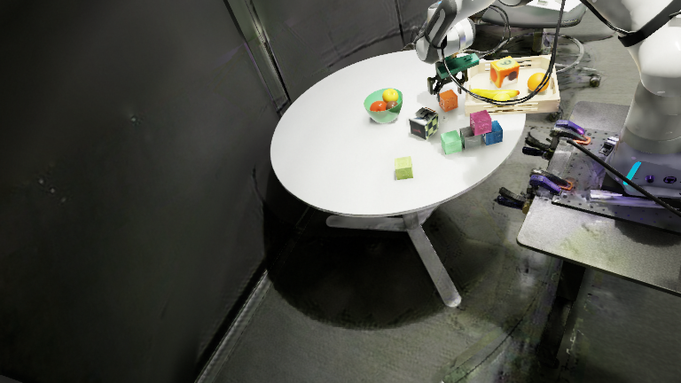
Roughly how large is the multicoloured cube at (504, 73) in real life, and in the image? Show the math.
Real span ≈ 9.9 cm
Opposite edges: (500, 59), (508, 85)
Span in the image = √((508 − 500)² + (85 − 59)²) = 27 px
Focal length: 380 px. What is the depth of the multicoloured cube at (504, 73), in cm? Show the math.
Depth = focal length × real span ÷ span in the image = 380 × 9.9 ÷ 27 = 139.3 cm
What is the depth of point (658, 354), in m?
1.389
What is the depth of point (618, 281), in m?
1.592
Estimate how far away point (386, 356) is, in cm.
163.2
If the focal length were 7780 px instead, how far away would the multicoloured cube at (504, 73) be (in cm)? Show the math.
Depth = focal length × real span ÷ span in the image = 7780 × 9.9 ÷ 27 = 2852.7 cm
